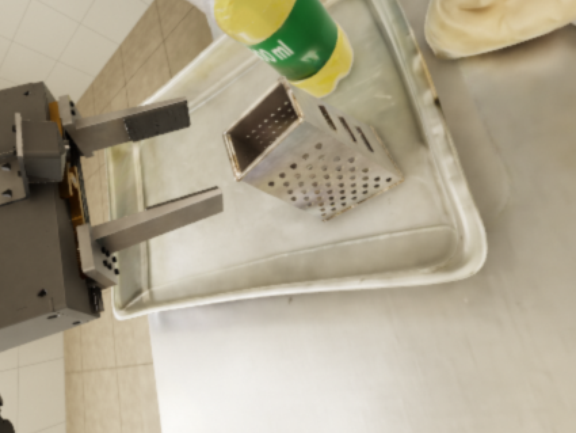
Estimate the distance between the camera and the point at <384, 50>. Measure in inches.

13.0 inches

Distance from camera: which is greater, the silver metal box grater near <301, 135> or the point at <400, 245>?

the point at <400, 245>

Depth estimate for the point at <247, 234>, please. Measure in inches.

15.5 inches

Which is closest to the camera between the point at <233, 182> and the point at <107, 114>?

the point at <107, 114>

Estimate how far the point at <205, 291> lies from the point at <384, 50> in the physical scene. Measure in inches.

13.8 inches

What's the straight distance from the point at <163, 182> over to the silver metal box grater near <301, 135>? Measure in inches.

14.5 inches

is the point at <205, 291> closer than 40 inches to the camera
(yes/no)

yes

